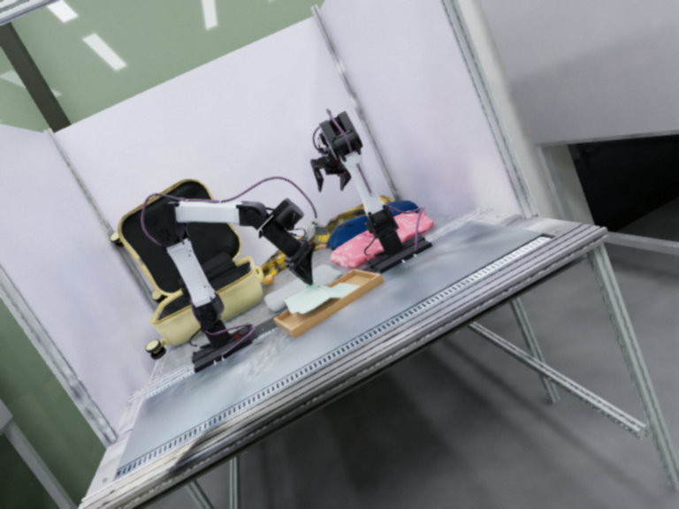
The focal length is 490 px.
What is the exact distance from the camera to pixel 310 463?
210.2cm

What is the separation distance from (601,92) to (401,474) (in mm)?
1643

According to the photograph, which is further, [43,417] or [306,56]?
[43,417]

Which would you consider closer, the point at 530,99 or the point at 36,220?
the point at 36,220

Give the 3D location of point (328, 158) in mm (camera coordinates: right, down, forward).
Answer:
(-41, -357, 1836)

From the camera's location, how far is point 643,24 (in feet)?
5.305

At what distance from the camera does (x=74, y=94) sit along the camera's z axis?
7.113ft

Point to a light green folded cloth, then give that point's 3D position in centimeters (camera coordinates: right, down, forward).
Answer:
(309,293), at (-8.5, 11.4, 142.4)

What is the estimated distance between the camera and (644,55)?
166.6cm

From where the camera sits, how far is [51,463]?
94.36 inches

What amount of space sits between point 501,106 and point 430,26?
1255mm

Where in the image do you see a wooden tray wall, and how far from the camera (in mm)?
(377, 280), 1395 mm

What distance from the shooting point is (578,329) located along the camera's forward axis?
2122 millimetres

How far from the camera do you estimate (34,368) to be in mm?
2311

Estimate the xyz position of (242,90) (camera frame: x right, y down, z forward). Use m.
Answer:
(-0.426, -0.721, 2.170)

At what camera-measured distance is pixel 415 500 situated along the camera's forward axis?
1.657 metres

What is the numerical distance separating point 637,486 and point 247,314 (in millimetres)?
1288

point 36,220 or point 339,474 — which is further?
point 339,474

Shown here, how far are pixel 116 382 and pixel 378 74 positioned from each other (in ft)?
4.666
